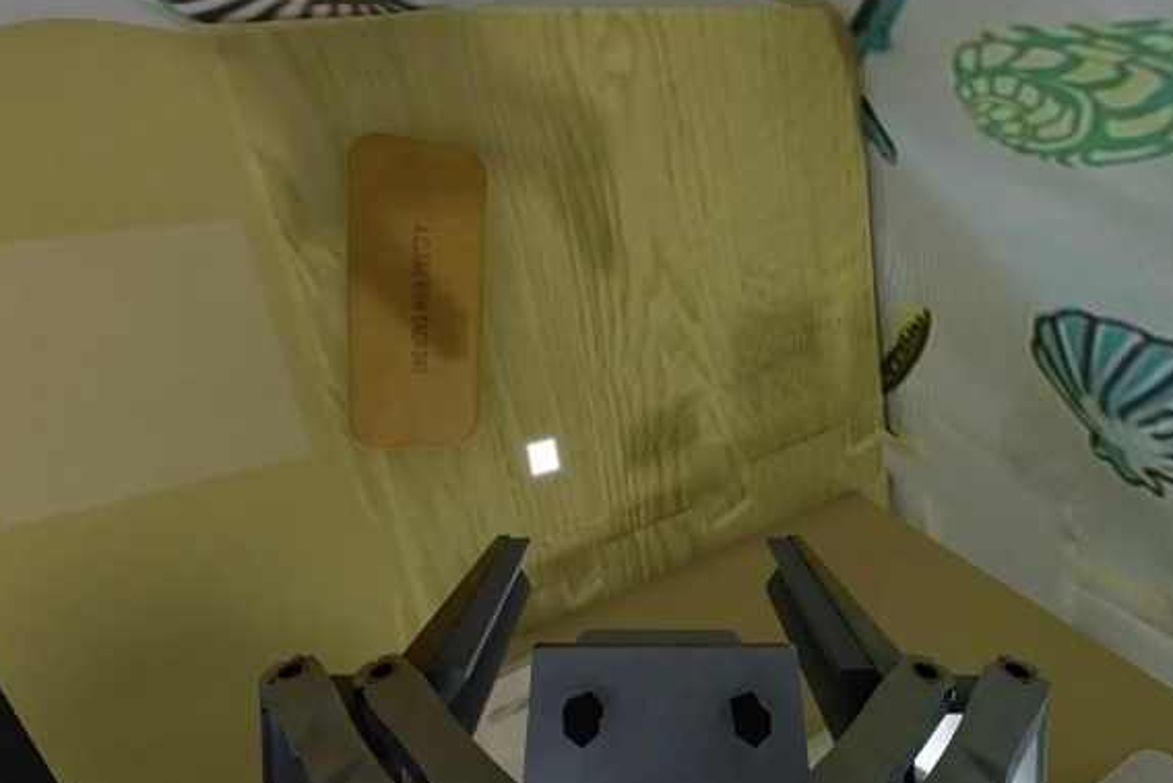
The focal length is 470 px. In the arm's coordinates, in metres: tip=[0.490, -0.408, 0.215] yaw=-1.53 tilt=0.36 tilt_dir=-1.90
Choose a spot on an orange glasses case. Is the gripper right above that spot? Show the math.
Orange glasses case: pixel (401, 251)
Spot straight below the gripper: (572, 415)
Offset right in the image ≈ -0.091 m
Offset up in the image ≈ 0.110 m
Image right, in the arm's axes = (cos(yaw), sin(yaw)) = (cos(-1.53), sin(-1.53)) = (0.041, -0.999)
Image up, in the arm's axes = (-sin(yaw), cos(yaw)) = (0.999, 0.041)
Move = offset right * image right + offset up * image up = -0.091 * (0.041, -0.999) + 0.110 * (0.999, 0.041) = (0.106, 0.095) m
Target = tip + move = (0.490, -0.408) + (0.106, 0.095) = (0.596, -0.313) m
Length of the move = sqrt(0.106^2 + 0.095^2) = 0.142 m
Lined up (within 0.02 m)? 0.142 >= 0.02, so no
